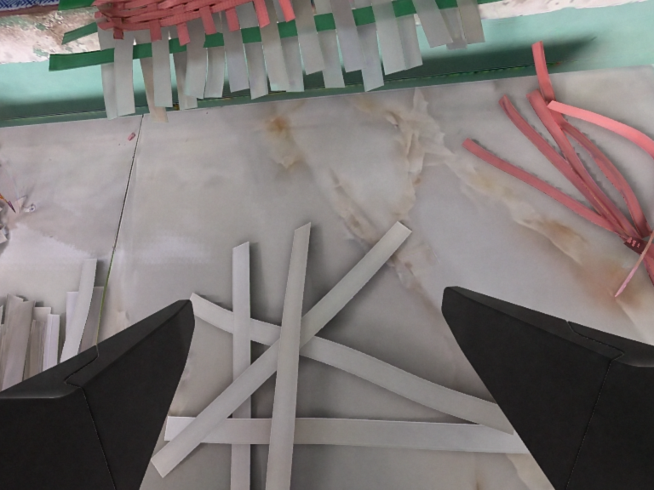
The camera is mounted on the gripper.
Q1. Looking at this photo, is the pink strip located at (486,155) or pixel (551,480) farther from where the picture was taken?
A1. the pink strip located at (486,155)

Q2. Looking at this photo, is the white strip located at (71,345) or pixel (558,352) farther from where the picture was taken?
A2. the white strip located at (71,345)

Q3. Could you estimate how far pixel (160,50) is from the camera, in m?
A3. about 0.276 m

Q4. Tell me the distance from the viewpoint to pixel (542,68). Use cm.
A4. about 36.5 cm

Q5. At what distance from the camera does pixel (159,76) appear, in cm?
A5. about 27.1 cm

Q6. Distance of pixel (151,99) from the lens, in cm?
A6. about 28.9 cm

